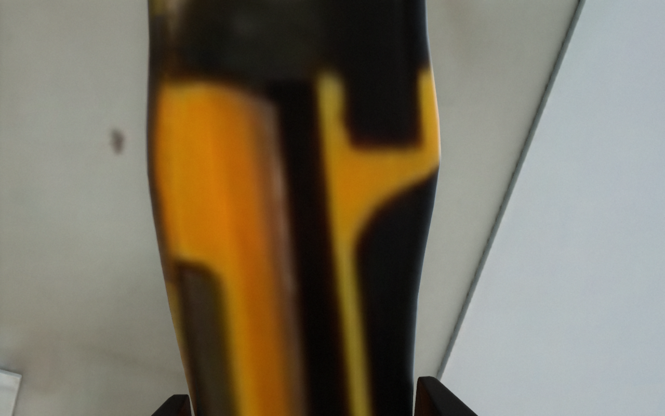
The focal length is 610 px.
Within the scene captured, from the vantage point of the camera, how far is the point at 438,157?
0.278ft

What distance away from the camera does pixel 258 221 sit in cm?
8.2

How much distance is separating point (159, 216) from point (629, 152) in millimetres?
119

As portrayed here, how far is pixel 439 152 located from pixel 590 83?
3.09 inches

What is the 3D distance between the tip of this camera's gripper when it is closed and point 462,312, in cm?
6.6

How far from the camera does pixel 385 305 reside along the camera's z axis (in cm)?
8.7

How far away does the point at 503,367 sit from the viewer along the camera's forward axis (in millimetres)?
165

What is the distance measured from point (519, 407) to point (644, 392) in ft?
0.116

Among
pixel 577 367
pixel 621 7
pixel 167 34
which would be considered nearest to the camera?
pixel 167 34

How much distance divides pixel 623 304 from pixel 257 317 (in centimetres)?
11.6

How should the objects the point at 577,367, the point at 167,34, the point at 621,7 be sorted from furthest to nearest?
the point at 577,367 → the point at 621,7 → the point at 167,34

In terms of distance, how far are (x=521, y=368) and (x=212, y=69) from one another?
127mm

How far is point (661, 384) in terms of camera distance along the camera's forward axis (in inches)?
6.64

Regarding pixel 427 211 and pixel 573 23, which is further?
pixel 573 23

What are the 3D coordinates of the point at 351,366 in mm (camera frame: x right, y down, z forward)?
(3, 23, 89)

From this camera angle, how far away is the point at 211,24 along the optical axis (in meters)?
0.074

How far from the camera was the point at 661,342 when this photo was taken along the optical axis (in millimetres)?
165

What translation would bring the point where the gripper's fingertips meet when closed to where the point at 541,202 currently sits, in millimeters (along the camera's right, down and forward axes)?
(58, -39, 41)

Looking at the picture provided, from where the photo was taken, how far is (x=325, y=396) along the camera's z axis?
0.090 meters

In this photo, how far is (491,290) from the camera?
0.158 m

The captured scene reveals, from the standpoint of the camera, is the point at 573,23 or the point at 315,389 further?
the point at 573,23

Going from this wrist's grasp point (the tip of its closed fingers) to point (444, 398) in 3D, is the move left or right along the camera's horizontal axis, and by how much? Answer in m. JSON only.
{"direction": "right", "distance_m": 0.023}

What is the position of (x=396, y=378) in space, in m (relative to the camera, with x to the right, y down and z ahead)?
(0.010, 0.025, 0.091)

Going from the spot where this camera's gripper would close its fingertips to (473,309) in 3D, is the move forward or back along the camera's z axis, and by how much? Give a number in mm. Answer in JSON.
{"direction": "forward", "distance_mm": 49}

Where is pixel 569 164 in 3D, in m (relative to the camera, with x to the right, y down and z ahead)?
(0.059, -0.011, 0.150)

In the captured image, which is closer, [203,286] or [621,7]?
[203,286]

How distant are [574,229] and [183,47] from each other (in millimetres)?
116
